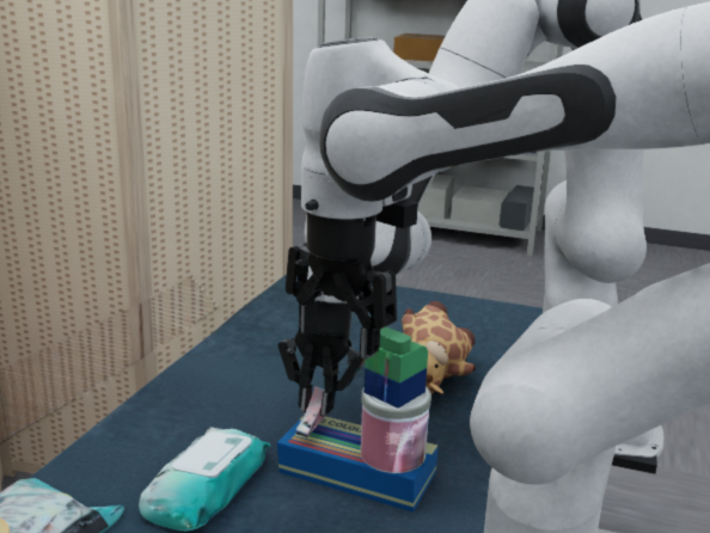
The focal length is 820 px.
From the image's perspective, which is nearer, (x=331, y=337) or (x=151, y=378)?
(x=331, y=337)

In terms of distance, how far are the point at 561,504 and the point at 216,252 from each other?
156.2 centimetres

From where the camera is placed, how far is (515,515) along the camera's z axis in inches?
30.70

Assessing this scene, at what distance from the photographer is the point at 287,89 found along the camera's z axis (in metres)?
2.21

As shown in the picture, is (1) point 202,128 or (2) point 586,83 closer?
(2) point 586,83

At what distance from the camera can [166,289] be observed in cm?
212.1

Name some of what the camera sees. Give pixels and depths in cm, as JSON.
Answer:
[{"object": "pink block", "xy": [306, 424], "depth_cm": 118.0}, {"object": "round can", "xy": [389, 452], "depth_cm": 111.1}, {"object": "blue box", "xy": [331, 466], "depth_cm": 115.7}, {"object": "wet wipes pack", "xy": [178, 503], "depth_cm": 107.0}]

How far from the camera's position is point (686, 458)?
259.6cm

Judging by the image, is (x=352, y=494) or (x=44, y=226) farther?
(x=44, y=226)

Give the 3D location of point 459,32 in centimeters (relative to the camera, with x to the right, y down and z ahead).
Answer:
(13.4, -29.9, 104.5)

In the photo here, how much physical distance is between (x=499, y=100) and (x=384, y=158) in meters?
0.11

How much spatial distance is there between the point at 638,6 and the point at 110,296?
1.51 meters

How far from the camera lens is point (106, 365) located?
2.17 metres

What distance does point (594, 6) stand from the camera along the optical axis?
3.232 ft

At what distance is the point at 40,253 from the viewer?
82.39 inches

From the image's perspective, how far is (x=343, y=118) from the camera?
2.304 ft

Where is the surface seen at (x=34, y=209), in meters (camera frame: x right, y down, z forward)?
(-0.802, -0.142, 2.049)

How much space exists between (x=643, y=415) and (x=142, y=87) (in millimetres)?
1532
